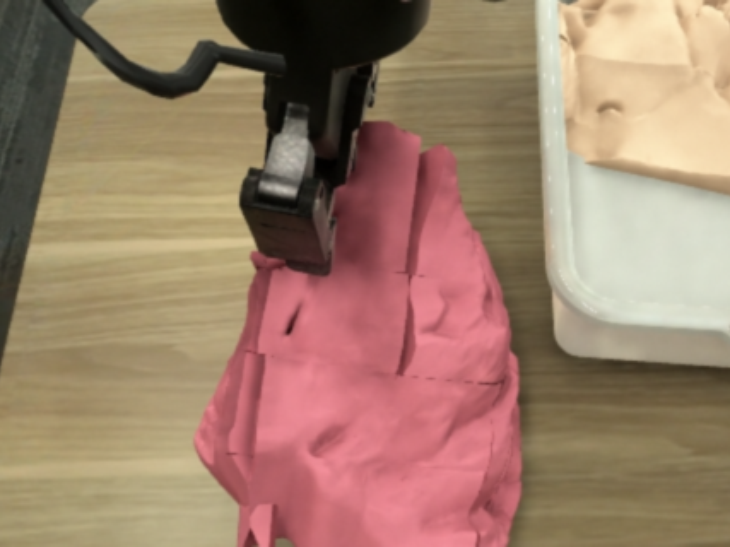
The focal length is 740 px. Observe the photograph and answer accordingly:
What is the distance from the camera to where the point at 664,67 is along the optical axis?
0.527 m

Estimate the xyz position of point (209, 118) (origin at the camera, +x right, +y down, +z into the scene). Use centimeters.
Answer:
(-12.4, -12.4, 59.4)

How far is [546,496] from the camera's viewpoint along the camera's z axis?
0.436 m

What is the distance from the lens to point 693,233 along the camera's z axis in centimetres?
52.6

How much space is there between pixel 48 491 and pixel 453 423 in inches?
9.98

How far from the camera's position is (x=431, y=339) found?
341 millimetres

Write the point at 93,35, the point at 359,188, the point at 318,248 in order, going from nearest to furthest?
the point at 93,35, the point at 318,248, the point at 359,188

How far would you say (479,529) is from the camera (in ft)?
1.211

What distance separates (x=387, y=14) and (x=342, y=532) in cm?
24.3

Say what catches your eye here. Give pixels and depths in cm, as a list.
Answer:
- white storage box (676, 269): 51.1 cm

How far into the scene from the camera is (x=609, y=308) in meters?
0.388

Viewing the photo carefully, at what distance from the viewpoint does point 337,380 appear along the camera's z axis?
34.9 cm

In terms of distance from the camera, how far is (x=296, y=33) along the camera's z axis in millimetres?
224

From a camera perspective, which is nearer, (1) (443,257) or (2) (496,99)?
(1) (443,257)

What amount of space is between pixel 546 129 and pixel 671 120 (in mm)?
140

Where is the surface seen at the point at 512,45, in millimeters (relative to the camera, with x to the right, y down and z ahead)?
(125, -194, 630)

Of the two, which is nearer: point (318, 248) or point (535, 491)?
point (318, 248)

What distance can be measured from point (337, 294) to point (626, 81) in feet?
1.027
